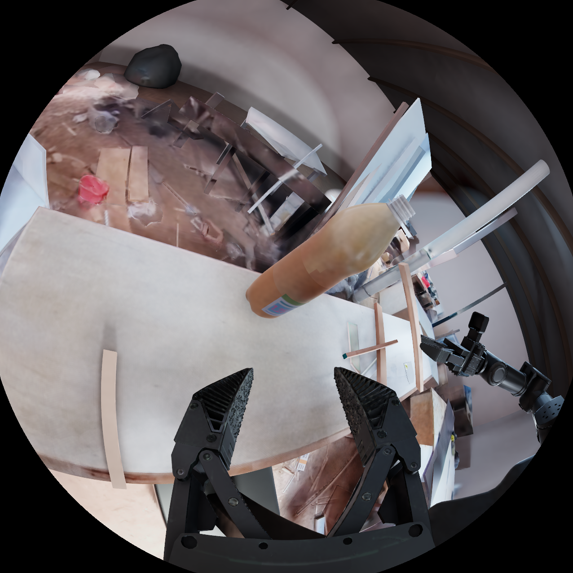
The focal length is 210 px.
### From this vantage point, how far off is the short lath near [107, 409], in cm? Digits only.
15.1

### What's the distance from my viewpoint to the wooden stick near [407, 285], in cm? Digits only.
34.0

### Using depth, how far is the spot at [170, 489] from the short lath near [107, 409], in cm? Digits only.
75.0

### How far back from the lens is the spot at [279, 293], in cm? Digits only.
30.7

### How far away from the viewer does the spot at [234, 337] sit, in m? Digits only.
0.337

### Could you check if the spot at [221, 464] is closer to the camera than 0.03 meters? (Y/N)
N

